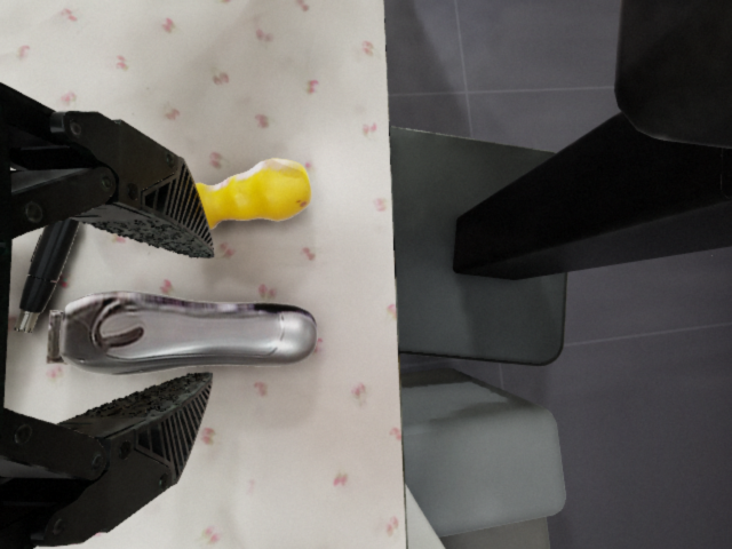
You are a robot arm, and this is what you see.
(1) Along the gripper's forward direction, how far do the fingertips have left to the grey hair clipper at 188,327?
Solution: 1.2 cm
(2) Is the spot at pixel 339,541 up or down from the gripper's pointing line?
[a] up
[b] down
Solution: [b] down
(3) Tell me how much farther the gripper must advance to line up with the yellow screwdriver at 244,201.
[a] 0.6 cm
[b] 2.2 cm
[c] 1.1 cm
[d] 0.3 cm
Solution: [b] 2.2 cm
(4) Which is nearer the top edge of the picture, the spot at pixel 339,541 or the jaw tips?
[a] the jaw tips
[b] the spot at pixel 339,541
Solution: [a] the jaw tips
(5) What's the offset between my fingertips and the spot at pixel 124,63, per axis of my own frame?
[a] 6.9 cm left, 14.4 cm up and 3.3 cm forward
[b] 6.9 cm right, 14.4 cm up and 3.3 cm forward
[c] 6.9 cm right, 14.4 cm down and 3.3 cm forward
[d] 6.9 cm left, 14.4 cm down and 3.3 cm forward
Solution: [a] 6.9 cm left, 14.4 cm up and 3.3 cm forward
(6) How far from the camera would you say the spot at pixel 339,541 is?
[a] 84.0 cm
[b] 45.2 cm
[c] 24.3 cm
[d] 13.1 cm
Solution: [c] 24.3 cm
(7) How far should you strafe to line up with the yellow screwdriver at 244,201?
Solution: 0.9 cm right
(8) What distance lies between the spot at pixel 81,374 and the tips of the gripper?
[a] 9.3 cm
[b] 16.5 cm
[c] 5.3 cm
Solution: [a] 9.3 cm
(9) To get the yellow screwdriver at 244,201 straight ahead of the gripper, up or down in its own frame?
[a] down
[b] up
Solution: [b] up
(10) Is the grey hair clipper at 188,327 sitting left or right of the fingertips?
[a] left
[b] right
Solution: [a] left
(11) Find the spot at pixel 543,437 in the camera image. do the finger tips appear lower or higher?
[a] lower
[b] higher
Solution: [b] higher
